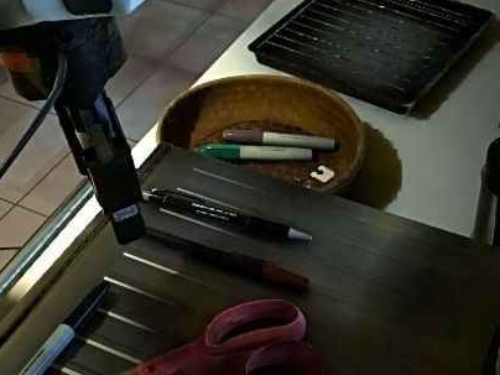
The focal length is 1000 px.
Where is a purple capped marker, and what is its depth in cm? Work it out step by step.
Location: (322, 142)
Edge pixels: (222, 134), (335, 141)
Span in pixels = sqrt((335 - 222)^2 + (141 - 134)^2) = 113 px
True span: about 13.9 cm
Depth = focal length * true span / span in pixels = 1000 * 13.9 / 113 = 123.0 cm
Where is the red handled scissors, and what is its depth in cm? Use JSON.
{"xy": [228, 360], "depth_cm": 65.0}
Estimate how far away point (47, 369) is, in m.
0.668
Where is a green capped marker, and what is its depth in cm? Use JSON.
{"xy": [302, 154], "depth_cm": 122.2}
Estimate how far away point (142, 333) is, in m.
0.691
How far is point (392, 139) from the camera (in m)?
1.276
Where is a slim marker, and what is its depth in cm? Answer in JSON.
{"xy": [57, 342], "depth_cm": 67.1}
